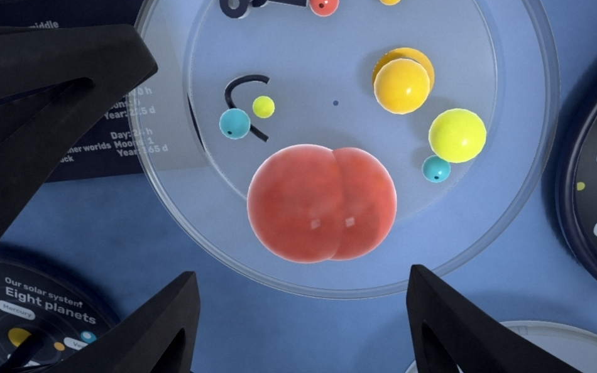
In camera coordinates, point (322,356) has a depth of 20.7 centimeters.
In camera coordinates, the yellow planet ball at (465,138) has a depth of 12.7 centimeters.
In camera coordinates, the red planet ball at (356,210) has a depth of 12.6 centimeters.
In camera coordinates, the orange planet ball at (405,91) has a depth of 12.3 centimeters.
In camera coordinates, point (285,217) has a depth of 12.4 centimeters.
